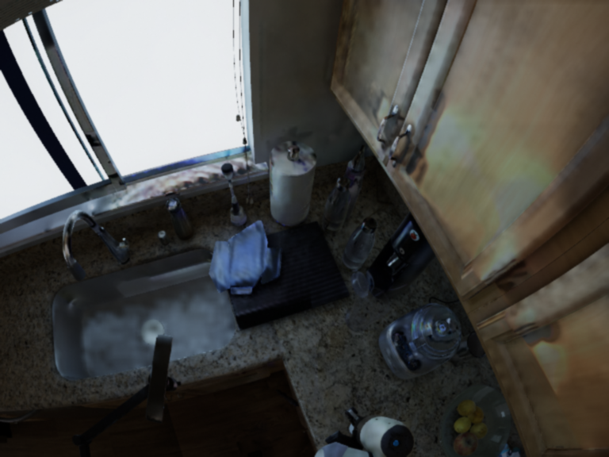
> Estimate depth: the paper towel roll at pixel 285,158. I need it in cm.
96.9 cm
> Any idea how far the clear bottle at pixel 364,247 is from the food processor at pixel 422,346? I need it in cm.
35.4 cm
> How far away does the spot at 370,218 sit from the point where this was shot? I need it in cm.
90.5 cm
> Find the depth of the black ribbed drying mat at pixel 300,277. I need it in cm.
107.3 cm
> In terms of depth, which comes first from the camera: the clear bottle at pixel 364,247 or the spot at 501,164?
the spot at 501,164
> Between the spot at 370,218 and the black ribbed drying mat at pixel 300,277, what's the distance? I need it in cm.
33.3 cm
